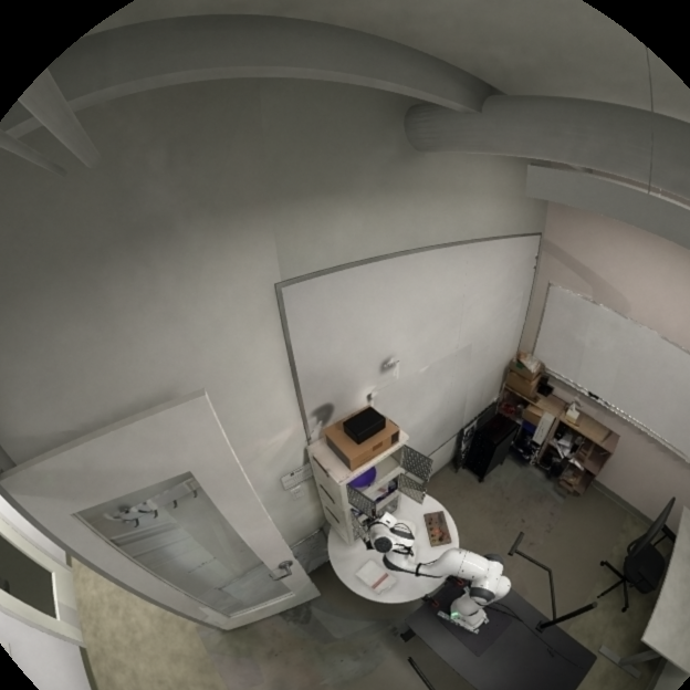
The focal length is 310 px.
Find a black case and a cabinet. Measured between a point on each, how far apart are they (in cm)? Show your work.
Black case: at (365, 429), depth ≈ 142.2 cm
Cabinet: at (321, 455), depth ≈ 152.7 cm
Difference in the image plane ≈ 26.9 cm
Depth difference = 152.7 - 142.2 = 10.5 cm
Total distance = √(difference in the image plane² + depth difference²) = √(26.9² + 10.5²) = 28.9 cm
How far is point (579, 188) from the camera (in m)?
0.299
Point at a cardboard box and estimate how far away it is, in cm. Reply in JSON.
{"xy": [388, 436], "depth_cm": 148.0}
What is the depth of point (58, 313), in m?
0.599
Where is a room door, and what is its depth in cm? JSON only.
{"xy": [186, 540], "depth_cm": 107.9}
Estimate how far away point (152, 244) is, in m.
0.724
